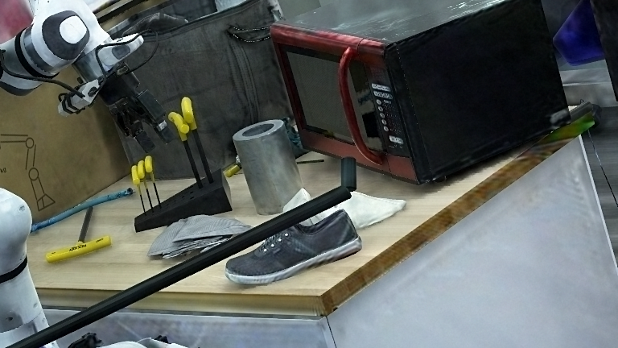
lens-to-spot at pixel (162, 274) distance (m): 3.40
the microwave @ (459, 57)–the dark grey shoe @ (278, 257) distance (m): 0.51
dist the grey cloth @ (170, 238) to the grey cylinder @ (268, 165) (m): 0.23
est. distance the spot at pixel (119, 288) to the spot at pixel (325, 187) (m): 0.47
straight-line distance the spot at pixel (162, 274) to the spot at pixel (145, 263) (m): 0.76
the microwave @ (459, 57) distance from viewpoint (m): 4.01
